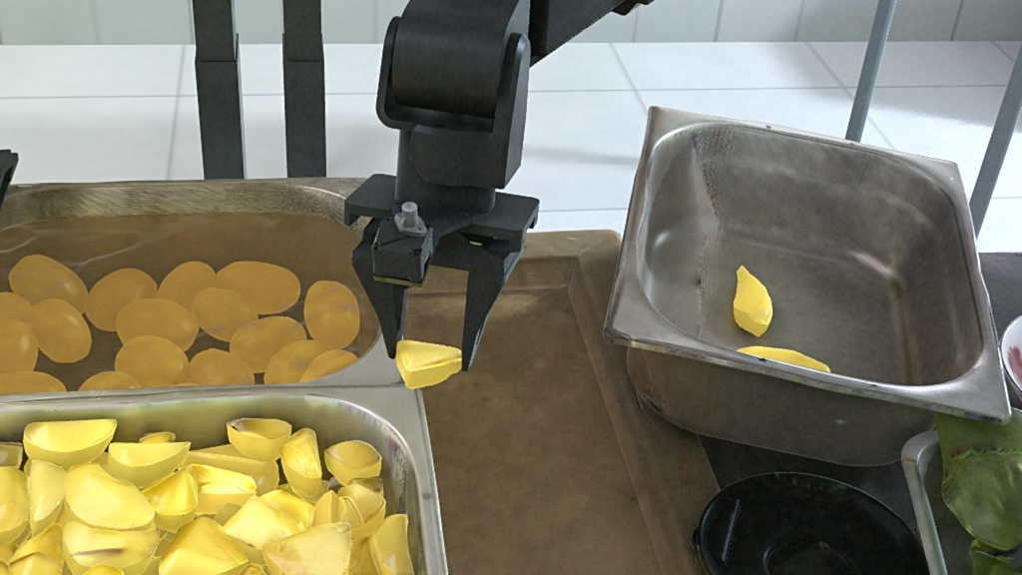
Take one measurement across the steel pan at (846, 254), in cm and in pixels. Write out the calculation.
Actual span ≈ 26.5 cm
Edge pixels: (618, 255), (997, 332)
Apparent span = √((997 − 618)² + (332 − 255)²) = 387 px
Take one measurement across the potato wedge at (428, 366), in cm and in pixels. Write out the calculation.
Actual span ≈ 2.5 cm
Edge pixels: (428, 343), (428, 385)
Apparent span = 385 − 343 = 42 px
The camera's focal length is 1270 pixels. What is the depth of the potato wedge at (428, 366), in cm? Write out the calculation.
Distance from the camera = focal length × actual span ÷ apparent span = 1270 × 2.5 ÷ 42 = 75.6 cm
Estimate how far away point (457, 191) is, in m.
0.696
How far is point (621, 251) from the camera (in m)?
0.899
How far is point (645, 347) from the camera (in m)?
0.822
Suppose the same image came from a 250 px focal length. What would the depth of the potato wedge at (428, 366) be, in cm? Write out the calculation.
Distance from the camera = focal length × actual span ÷ apparent span = 250 × 2.5 ÷ 42 = 14.9 cm
